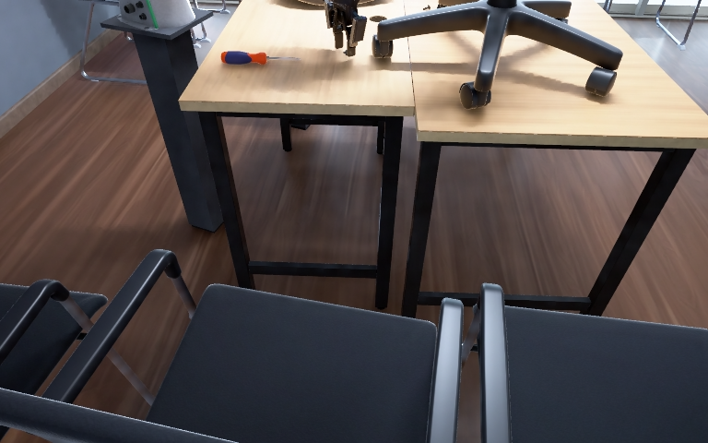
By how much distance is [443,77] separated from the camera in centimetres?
111.9

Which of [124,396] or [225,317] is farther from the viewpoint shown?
[124,396]

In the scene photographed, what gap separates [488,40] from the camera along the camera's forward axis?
0.99 meters

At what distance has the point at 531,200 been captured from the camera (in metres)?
1.97

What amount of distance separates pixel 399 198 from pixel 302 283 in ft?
1.89

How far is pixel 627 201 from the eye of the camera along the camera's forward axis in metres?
1.97

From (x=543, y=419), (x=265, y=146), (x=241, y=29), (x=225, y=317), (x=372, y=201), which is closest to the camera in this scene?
(x=543, y=419)

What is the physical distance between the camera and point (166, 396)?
841mm

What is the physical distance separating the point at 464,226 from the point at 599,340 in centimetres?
93.7

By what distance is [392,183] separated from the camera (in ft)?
3.96

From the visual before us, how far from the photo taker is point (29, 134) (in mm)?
2309

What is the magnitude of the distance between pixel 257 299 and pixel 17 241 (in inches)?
50.66

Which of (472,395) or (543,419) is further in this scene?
(472,395)

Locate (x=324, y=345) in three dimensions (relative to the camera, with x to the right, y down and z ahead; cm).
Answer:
(-5.6, 23.7, 92.6)

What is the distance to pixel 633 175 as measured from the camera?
6.879ft

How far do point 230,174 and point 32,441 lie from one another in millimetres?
848

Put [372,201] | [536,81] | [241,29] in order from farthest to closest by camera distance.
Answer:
[372,201], [241,29], [536,81]

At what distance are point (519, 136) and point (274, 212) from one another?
1155mm

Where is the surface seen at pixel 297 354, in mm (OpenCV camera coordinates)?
(-107, 251, 911)

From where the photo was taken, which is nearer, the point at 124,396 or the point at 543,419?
the point at 543,419

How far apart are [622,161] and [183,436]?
90.29 inches

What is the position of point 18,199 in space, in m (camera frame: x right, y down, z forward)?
(-1.348, -0.087, 1.949)

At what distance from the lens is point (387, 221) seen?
1.30 meters
